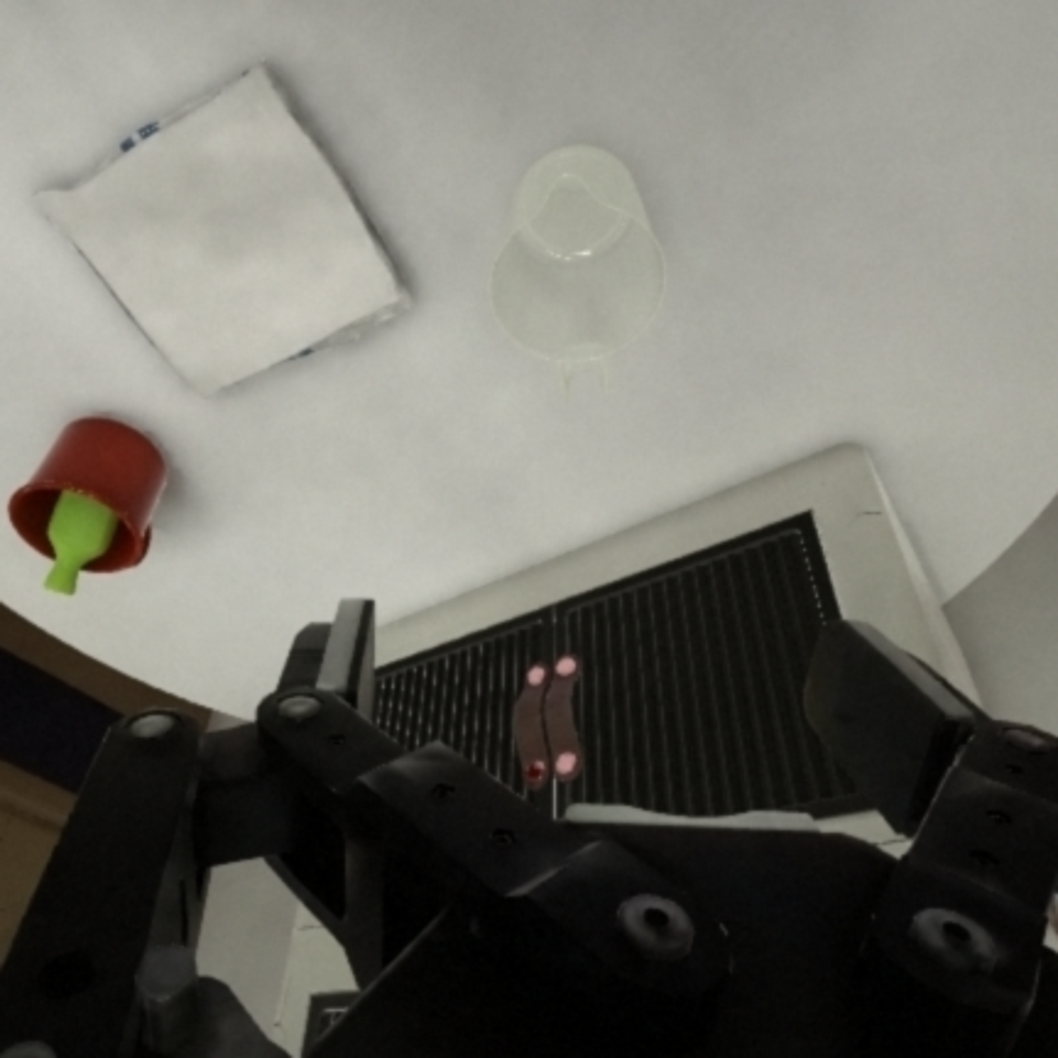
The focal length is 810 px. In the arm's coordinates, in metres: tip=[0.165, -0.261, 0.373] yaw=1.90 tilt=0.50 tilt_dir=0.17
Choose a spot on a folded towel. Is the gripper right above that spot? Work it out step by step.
Folded towel: at (295, 241)
Spot straight below the gripper: (566, 58)
Gap right in the image: about -0.134 m
Gap up in the image: about -0.094 m
Image right, in the arm's axes = (cos(yaw), sin(yaw)) = (cos(1.90), sin(1.90)) = (-0.323, 0.946)
Image up, in the arm's axes = (-sin(yaw), cos(yaw)) = (-0.946, -0.323)
Move = gap right * image right + gap up * image up = -0.134 * (-0.323, 0.946) + (-0.094) * (-0.946, -0.323) = (0.132, -0.096) m
New position = tip + move = (0.165, -0.261) + (0.132, -0.096) = (0.297, -0.357) m
Distance to move = sqrt(0.132^2 + (-0.096)^2) = 0.163 m
Lined up (within 0.02 m)? 0.163 >= 0.02, so no
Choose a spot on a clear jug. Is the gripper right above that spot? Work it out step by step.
Clear jug: at (584, 233)
Spot straight below the gripper: (566, 58)
Gap right in the image: about 0.024 m
Gap up in the image: about -0.083 m
Image right, in the arm's axes = (cos(yaw), sin(yaw)) = (cos(1.90), sin(1.90)) = (-0.323, 0.946)
Image up, in the arm's axes = (-sin(yaw), cos(yaw)) = (-0.946, -0.323)
Move = gap right * image right + gap up * image up = 0.024 * (-0.323, 0.946) + (-0.083) * (-0.946, -0.323) = (0.071, 0.050) m
New position = tip + move = (0.165, -0.261) + (0.071, 0.050) = (0.236, -0.211) m
Distance to move = sqrt(0.071^2 + 0.050^2) = 0.087 m
Lined up (within 0.02 m)? 0.087 >= 0.02, so no
